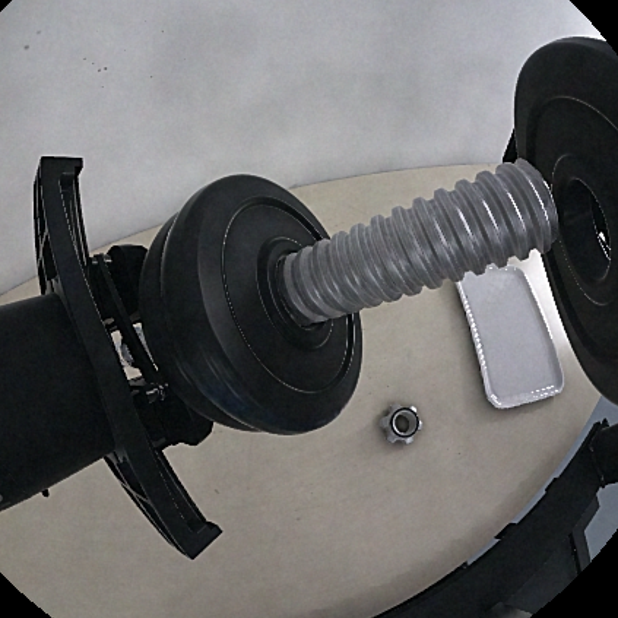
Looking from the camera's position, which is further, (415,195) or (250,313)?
(415,195)

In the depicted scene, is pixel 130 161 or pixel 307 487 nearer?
pixel 307 487

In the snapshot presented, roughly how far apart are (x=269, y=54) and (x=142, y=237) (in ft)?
1.301

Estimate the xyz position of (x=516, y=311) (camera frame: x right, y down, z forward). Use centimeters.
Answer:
(37.0, 1.1, 40.2)

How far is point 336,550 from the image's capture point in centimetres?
22.8

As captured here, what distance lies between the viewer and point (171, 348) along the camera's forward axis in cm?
6.5

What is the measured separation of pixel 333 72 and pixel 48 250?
50.2cm

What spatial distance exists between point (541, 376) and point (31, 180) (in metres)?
0.900

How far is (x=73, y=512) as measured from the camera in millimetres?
200

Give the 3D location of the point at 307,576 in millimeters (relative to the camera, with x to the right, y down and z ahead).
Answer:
(5, 298, 209)

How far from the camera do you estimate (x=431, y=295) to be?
0.414 meters

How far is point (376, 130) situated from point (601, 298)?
588mm

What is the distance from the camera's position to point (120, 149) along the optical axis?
0.315m

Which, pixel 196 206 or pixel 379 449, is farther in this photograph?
pixel 379 449

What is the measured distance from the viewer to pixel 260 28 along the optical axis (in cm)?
25.1

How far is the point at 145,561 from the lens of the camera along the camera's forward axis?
19.1cm

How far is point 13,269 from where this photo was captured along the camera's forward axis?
0.339 metres
